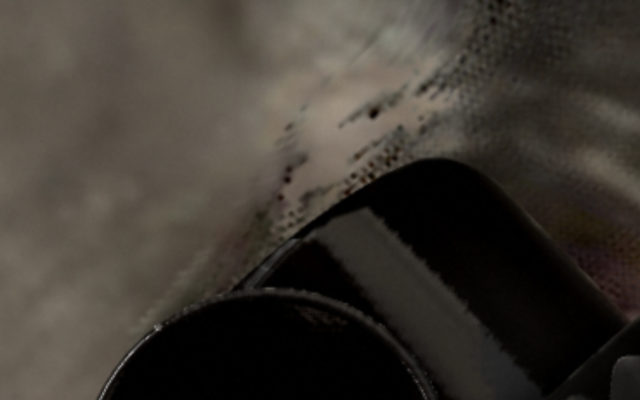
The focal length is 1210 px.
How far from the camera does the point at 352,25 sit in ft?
0.666

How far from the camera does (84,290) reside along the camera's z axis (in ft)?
0.691

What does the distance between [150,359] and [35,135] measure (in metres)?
0.096

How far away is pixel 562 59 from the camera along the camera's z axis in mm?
209

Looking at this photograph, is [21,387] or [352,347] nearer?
[352,347]

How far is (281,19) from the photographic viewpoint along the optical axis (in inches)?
7.79

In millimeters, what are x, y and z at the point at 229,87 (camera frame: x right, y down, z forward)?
(-15, -19, 206)

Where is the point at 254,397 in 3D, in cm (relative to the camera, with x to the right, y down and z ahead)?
(-0.7, 2.1, 12.9)

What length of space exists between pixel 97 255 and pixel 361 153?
51 millimetres

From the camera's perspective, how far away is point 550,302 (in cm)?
14.1

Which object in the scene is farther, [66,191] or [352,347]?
[66,191]

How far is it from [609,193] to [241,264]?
6.8 cm

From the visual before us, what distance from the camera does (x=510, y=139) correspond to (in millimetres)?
220

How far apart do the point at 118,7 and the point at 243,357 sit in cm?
8.2

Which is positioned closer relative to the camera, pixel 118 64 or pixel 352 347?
pixel 352 347

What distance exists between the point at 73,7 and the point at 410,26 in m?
0.059

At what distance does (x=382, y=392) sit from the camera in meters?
0.113

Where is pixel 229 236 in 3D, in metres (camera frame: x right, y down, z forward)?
(-0.016, 0.007, 0.220)

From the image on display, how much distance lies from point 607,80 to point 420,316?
9.0cm

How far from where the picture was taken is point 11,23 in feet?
0.555

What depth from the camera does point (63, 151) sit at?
196mm
